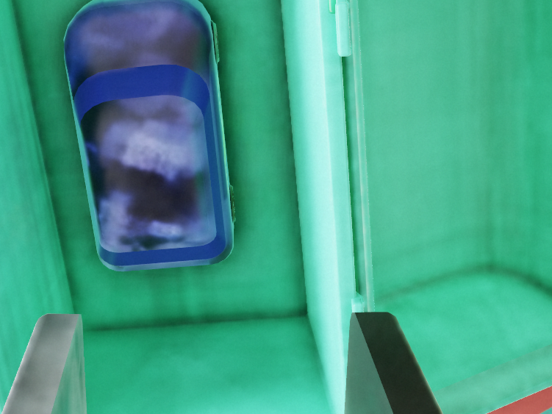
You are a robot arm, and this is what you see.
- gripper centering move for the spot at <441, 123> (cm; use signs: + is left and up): (-5.9, +1.4)
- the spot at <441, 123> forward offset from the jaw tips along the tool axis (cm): 9.0
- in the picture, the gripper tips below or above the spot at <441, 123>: below
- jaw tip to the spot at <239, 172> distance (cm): 9.7
